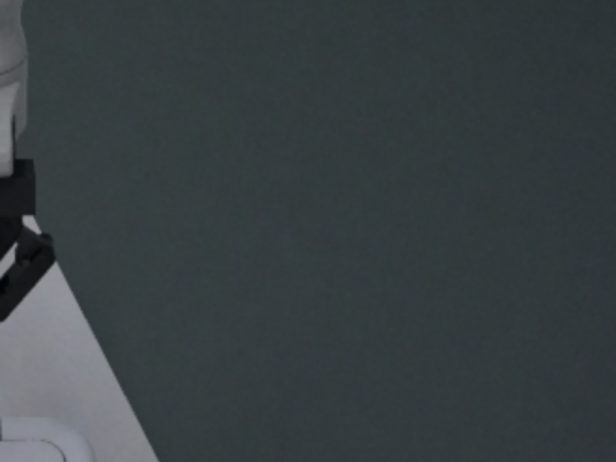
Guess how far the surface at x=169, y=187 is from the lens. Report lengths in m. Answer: 3.48m
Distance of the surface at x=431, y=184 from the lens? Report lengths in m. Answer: 3.52m
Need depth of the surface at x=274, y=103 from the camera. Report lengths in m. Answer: 3.59m
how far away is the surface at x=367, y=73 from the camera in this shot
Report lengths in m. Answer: 3.64m
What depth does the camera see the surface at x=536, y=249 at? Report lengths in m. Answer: 3.46m
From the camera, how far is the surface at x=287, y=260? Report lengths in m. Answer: 3.42m
